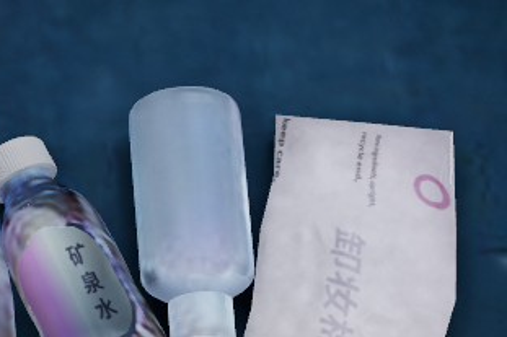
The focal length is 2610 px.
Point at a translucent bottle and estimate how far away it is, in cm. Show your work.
Position in the image: (214, 222)
Endpoints: (183, 86), (198, 291)
Size in pixels = √((198 − 183)² + (291 − 86)²) = 206 px
True size ≈ 9.8 cm
Distance from the camera = focal length × true size ÷ size in pixels = 2610 × 9.8 ÷ 206 = 124.2 cm
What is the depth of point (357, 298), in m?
1.173
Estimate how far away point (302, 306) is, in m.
1.174
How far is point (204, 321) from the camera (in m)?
1.161
